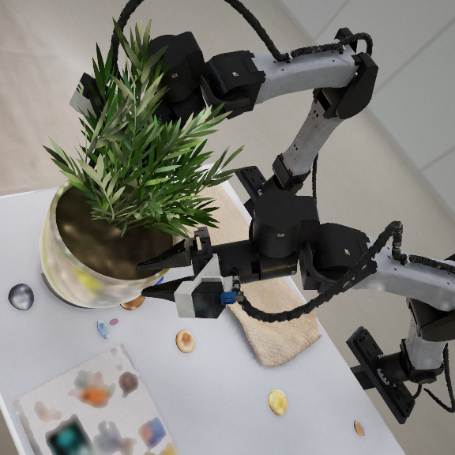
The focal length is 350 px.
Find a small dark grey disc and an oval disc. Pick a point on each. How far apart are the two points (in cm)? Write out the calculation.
Small dark grey disc: at (24, 298), depth ≈ 49.9 cm
Oval disc: at (182, 342), depth ≈ 59.7 cm
Gap in the image plane ≈ 23.5 cm
Depth gap = 59.7 − 49.9 = 9.8 cm
Total distance = √(gap in the image plane² + depth gap²) = √(23.5² + 9.8²) = 25.5 cm
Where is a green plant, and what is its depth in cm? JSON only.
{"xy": [115, 235], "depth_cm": 47.5}
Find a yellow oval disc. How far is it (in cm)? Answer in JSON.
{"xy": [278, 401], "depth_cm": 64.1}
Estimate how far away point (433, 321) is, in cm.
53.7
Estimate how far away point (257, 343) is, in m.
0.662
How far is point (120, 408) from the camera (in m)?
0.493
